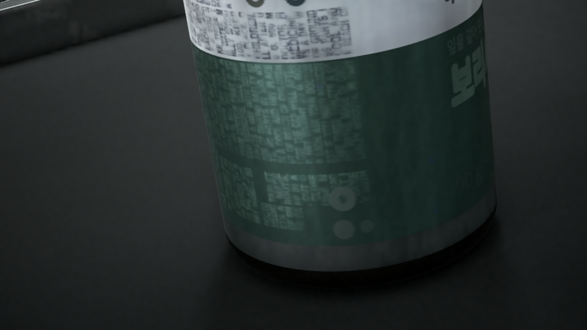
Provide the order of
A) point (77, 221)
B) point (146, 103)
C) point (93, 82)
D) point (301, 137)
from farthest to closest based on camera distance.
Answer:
point (93, 82) > point (146, 103) > point (77, 221) > point (301, 137)

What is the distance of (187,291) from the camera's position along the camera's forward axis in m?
0.260

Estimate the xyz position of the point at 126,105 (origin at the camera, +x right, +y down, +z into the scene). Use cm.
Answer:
(-5.4, -1.9, 37.7)

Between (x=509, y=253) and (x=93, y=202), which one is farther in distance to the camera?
(x=93, y=202)

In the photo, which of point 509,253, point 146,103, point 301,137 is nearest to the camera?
point 301,137

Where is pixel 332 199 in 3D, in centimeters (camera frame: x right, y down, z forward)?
(0.8, 0.7, 23.7)

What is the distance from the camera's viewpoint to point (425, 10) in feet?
0.743

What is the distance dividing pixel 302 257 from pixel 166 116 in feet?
0.424

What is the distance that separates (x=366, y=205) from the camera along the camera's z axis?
9.36 inches

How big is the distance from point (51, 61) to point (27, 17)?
0.064ft

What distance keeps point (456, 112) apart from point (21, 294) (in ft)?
0.357

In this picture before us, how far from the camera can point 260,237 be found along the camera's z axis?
0.821 feet

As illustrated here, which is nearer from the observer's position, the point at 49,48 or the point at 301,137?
the point at 301,137

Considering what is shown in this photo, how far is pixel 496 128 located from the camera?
0.319m

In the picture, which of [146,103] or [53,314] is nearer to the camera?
[53,314]

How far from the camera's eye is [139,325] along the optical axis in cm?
24.9

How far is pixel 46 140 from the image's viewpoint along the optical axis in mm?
358

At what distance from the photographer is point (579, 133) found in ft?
1.013

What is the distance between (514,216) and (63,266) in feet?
0.353

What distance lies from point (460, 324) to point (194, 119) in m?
0.148

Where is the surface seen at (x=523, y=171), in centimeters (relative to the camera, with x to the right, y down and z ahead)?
(5.8, 0.2, 29.3)

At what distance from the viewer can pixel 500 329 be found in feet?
0.751
